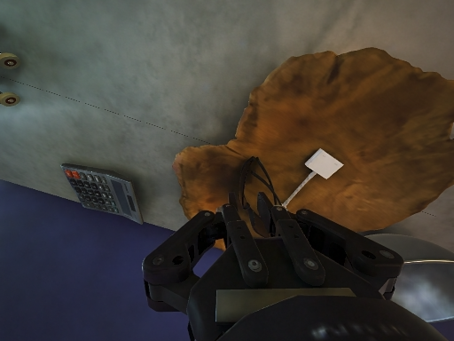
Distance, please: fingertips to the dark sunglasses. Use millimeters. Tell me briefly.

It's 38 mm.

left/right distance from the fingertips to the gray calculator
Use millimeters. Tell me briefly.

It comes to 228 mm to the left.

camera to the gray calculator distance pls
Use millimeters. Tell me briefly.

Approximately 265 mm.

